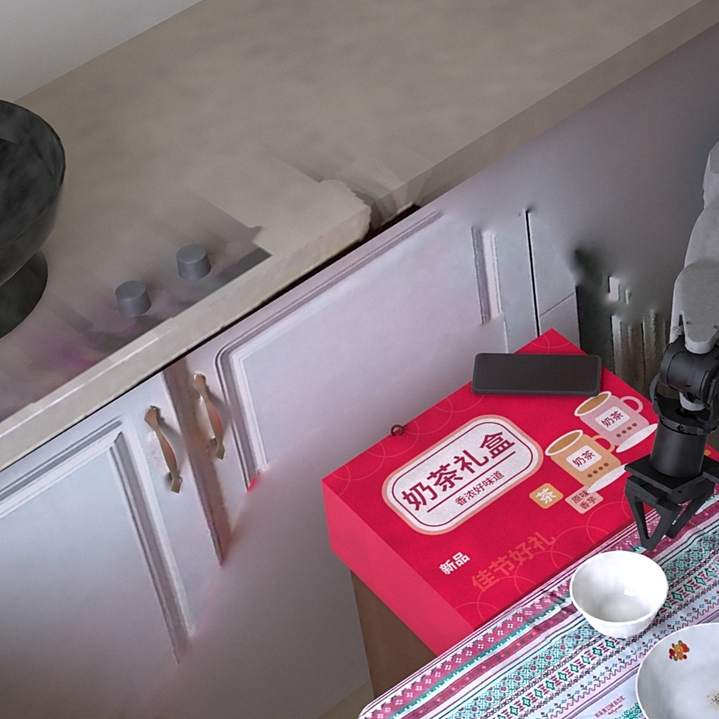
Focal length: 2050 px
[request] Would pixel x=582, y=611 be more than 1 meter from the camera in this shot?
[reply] yes
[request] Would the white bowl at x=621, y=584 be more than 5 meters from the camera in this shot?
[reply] no
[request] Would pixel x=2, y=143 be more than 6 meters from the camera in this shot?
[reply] no
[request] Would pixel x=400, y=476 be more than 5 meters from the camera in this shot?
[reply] no
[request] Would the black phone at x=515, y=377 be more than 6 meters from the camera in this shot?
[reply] no
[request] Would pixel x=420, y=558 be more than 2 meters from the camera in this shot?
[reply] yes
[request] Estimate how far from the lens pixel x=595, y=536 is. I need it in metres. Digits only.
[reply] 2.45
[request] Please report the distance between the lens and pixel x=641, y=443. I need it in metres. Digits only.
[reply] 2.56
